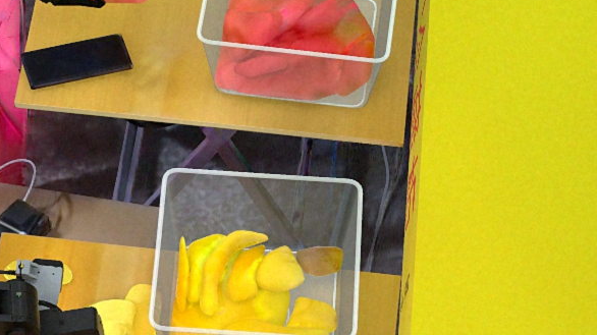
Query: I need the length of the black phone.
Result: Around 0.16 m long.
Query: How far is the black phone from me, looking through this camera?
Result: Looks like 4.50 m.
